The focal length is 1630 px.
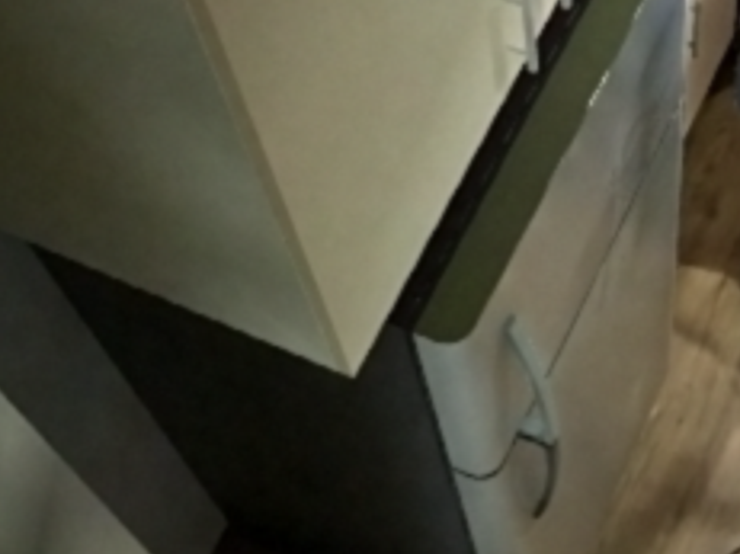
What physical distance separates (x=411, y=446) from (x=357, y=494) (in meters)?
0.45

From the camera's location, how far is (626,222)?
254.1 cm

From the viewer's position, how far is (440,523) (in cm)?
271.1

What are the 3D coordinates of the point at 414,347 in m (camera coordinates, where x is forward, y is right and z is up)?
(2.007, 0.055, -0.086)

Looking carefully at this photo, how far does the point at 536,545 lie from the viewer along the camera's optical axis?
2878 millimetres

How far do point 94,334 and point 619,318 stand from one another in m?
0.88

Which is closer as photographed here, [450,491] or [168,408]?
[450,491]

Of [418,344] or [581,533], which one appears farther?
[581,533]

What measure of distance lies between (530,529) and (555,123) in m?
0.95

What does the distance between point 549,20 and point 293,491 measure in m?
1.22

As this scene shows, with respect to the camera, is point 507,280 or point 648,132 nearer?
point 507,280

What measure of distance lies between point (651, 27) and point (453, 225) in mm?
442

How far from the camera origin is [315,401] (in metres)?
2.42

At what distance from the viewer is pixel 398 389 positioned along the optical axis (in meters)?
2.18

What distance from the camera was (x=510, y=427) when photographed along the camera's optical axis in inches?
91.55

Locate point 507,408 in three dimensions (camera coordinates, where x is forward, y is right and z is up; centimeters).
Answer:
(226.0, 19.0, -18.2)

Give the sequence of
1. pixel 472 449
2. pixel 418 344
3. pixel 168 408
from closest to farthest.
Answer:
1. pixel 418 344
2. pixel 472 449
3. pixel 168 408

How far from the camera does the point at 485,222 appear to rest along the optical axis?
199.5 centimetres

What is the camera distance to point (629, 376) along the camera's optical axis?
3127 millimetres

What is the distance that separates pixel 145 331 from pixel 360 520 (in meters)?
0.65

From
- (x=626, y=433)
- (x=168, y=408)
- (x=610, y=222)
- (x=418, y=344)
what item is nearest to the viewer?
(x=418, y=344)

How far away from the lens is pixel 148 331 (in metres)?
2.52

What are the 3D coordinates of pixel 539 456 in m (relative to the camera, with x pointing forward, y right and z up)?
(2.598, 0.270, -0.286)
